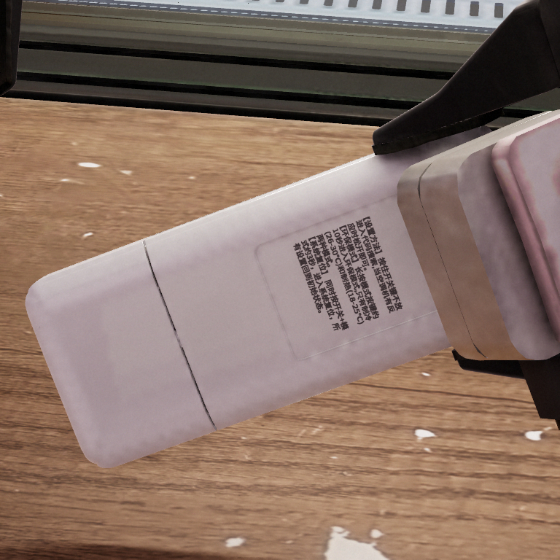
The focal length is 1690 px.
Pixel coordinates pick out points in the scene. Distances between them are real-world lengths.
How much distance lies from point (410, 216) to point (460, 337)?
26mm

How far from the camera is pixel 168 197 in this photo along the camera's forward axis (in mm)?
621

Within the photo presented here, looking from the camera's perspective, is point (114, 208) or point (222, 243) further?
point (114, 208)

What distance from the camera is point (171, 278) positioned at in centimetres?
43.5

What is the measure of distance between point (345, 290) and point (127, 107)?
270 millimetres

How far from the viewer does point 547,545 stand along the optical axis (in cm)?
46.4

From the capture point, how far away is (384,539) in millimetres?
464

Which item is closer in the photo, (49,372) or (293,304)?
(293,304)

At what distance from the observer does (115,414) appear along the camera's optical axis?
44.1cm

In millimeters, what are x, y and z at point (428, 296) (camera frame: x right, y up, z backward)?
(38, -4, -433)

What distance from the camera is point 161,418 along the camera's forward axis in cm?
44.1

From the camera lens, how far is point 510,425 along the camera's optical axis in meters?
0.509

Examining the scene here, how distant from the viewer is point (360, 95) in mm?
692

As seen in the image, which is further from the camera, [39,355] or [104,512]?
[39,355]

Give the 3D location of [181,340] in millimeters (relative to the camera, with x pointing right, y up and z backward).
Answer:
(-25, -16, -437)

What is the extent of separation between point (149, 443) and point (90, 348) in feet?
0.097

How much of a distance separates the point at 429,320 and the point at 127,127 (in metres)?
0.263

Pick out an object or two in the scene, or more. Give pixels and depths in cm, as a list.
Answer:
- white battery cover (83,319): 43.8 cm
